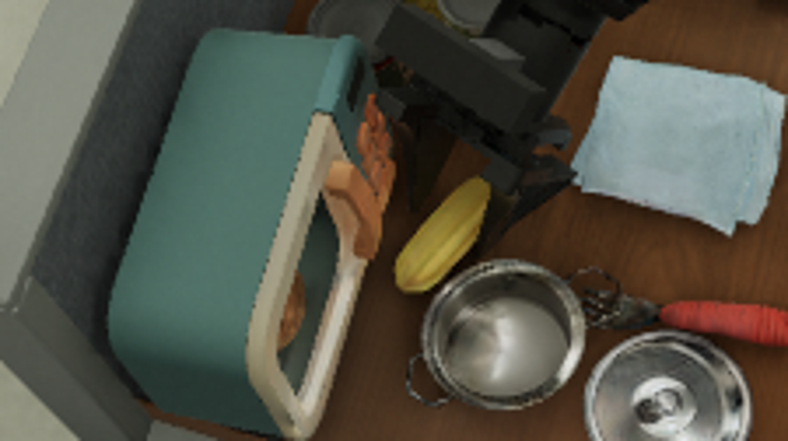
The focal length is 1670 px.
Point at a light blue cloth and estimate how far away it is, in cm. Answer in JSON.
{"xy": [709, 127], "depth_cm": 103.3}
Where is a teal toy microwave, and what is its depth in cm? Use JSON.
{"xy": [306, 106], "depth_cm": 94.5}
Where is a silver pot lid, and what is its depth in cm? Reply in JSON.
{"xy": [691, 397], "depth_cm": 97.0}
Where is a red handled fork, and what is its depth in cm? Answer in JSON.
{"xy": [709, 320], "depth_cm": 97.2}
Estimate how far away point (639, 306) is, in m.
1.001
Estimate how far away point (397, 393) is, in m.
1.022
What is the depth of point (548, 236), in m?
1.040
